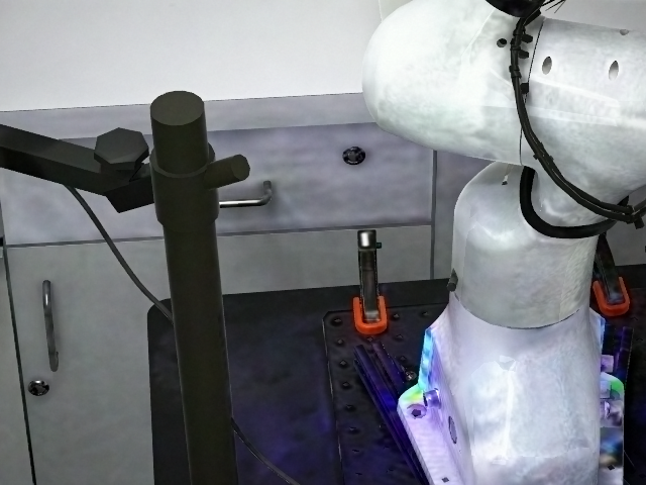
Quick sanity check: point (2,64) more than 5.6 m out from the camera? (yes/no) no
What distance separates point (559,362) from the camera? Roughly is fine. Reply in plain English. Roughly 2.0 m.
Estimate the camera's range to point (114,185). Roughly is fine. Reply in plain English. Estimated at 1.6 m.
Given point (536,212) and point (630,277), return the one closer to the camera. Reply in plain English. Should be point (536,212).
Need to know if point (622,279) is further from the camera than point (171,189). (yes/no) yes
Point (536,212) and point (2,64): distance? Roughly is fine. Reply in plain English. 0.7 m
